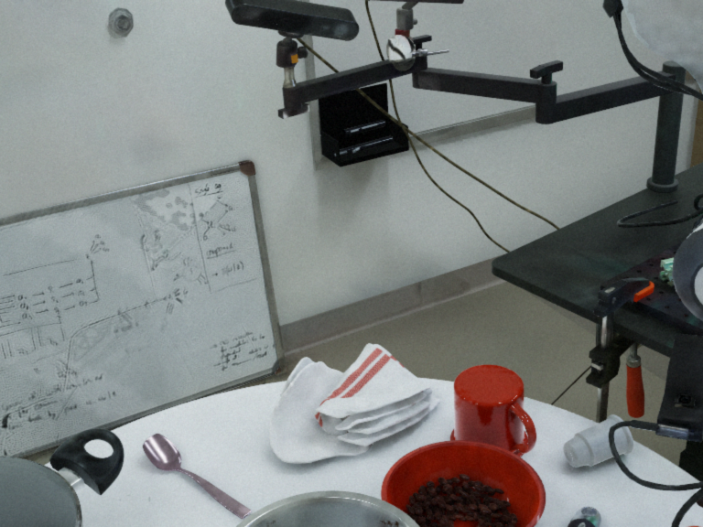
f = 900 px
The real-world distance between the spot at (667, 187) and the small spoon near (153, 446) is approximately 0.85 metres.
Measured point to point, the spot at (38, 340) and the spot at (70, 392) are 0.16 metres apart.
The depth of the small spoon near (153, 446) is 1.05 metres.
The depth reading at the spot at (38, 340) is 2.16 metres.
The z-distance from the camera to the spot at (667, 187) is 1.37 metres.
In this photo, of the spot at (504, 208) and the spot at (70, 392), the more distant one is the spot at (504, 208).
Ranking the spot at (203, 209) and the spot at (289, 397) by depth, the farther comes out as the spot at (203, 209).
